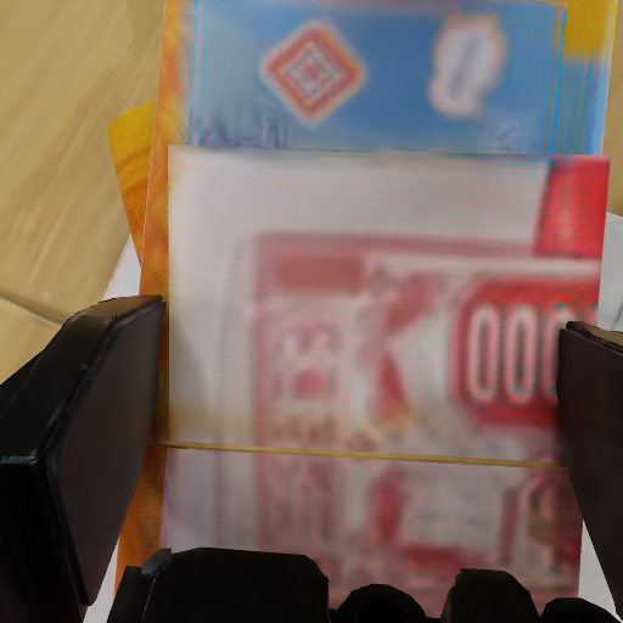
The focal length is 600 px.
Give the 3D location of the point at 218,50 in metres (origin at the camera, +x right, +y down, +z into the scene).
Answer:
(-0.015, -0.043, 0.099)

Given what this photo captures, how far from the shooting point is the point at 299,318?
0.100m

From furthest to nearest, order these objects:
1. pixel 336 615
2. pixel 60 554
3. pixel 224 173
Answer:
pixel 224 173
pixel 60 554
pixel 336 615

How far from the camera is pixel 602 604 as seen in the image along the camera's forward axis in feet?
0.680

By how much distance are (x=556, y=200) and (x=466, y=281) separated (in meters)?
0.021

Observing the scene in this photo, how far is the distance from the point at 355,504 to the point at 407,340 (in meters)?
0.029

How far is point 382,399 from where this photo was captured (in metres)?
0.102

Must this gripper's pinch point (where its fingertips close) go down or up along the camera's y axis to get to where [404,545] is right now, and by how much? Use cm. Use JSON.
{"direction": "down", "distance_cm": 3.9}

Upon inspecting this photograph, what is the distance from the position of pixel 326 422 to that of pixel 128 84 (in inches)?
6.88

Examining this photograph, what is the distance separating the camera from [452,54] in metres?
0.100

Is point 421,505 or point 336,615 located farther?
point 421,505

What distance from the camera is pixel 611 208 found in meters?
0.219

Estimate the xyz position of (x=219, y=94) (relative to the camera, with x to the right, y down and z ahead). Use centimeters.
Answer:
(-1.5, -3.6, 9.9)

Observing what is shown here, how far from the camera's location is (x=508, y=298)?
103 millimetres

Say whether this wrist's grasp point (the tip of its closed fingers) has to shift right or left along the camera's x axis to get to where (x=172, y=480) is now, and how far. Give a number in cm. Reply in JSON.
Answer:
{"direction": "left", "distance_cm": 3.2}

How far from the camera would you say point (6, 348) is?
0.727 feet

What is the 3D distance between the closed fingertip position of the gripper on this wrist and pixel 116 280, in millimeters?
129

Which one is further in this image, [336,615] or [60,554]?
[60,554]

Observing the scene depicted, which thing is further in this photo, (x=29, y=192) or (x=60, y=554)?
(x=29, y=192)

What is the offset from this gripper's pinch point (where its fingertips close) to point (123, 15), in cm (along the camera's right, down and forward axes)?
(-7.9, -11.1, 11.3)

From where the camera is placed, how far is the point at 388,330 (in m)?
0.102

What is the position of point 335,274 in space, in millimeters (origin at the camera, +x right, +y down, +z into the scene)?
(4, -6, 101)

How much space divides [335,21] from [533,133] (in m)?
0.039

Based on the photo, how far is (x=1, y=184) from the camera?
8.77 inches

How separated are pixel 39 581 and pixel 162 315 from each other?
43mm

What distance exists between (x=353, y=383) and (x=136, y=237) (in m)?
0.094

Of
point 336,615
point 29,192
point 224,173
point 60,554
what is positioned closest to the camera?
point 336,615
